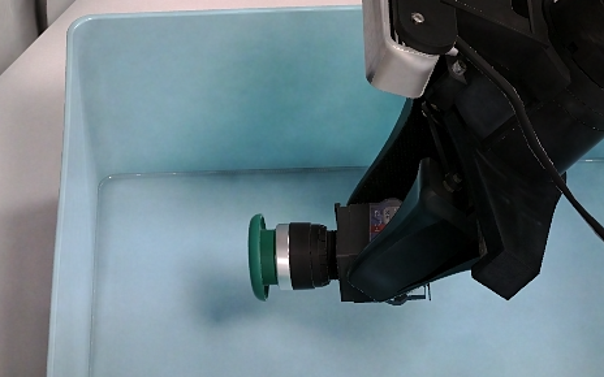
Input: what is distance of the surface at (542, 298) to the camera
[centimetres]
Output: The camera is 97.4 cm from the surface at (542, 298).
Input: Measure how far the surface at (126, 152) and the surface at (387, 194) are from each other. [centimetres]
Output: roughly 16.4 cm
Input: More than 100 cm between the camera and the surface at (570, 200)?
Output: no
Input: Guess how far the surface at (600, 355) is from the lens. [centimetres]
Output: Maybe 95.1 cm.
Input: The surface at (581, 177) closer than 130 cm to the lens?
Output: yes
